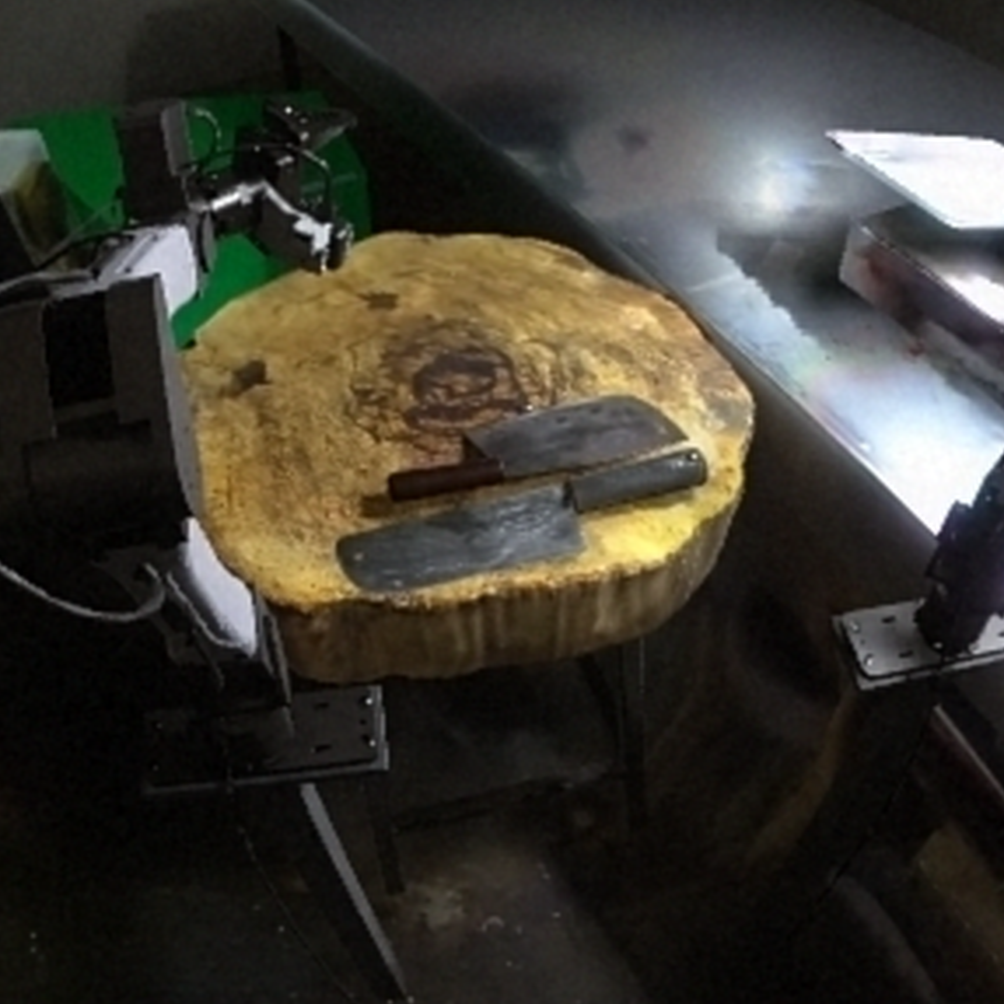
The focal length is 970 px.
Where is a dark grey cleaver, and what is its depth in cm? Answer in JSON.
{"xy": [547, 536], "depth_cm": 91.9}
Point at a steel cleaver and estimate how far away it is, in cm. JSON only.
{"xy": [589, 442], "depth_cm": 100.9}
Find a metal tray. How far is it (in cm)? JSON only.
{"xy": [970, 190], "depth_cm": 110.0}
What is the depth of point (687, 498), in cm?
98.1
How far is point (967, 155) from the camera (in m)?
1.219
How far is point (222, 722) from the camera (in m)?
0.705
